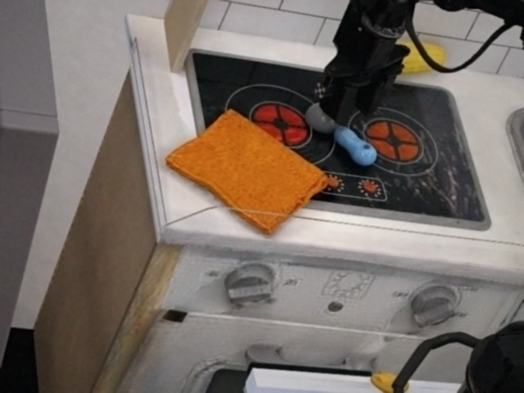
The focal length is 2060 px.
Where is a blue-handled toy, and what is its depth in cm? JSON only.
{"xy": [360, 151], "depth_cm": 187.2}
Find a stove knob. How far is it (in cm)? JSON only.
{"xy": [441, 303], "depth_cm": 187.1}
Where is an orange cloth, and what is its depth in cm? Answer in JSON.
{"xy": [262, 164], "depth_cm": 182.7}
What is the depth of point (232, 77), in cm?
191.7
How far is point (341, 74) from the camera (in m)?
1.796
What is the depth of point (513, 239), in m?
1.887
